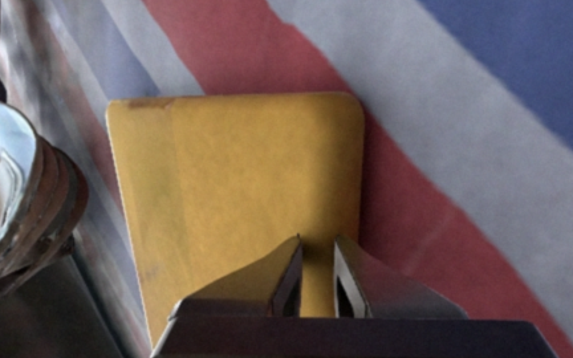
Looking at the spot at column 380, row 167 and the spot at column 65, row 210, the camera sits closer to the spot at column 380, row 167.
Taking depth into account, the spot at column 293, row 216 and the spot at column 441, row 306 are 8.1 cm apart.
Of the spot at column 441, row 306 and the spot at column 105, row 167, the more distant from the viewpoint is the spot at column 105, row 167.
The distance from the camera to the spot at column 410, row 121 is 12.5 cm.
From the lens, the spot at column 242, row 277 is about 8.9 cm away.
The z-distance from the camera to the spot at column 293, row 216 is 14.4 cm.
